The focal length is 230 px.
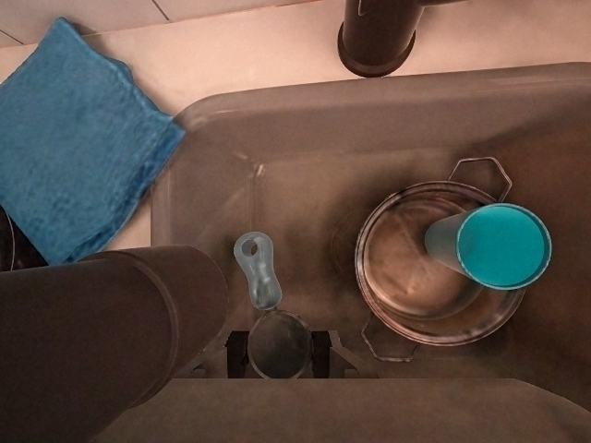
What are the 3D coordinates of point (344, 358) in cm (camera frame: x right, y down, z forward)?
(2.3, 6.4, 10.8)

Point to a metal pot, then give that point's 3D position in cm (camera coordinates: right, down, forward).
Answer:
(413, 289), at (8.6, 4.9, 17.0)

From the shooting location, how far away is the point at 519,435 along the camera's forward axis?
0.214 ft

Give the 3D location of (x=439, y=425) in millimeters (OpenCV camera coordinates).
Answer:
(42, 59, 68)

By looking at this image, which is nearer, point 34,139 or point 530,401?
point 530,401

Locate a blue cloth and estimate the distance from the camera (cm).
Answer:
(74, 101), 12.8 cm

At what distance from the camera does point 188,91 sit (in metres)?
0.131

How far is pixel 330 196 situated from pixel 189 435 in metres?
0.152

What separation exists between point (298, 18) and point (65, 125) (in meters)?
0.139

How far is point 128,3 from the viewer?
0.402 feet

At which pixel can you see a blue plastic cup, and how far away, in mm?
(503,231), 135 mm

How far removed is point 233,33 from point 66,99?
0.322ft

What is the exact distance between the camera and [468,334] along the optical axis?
13.9 cm

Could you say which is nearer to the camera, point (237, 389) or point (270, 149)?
point (237, 389)

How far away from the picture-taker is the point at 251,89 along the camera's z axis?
0.126 m

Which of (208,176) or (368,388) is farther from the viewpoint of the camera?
(208,176)

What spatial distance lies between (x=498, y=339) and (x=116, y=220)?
0.837 feet

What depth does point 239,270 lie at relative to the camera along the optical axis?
0.577 feet

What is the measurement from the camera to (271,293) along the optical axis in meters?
0.130

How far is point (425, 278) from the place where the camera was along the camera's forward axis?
17.0 cm
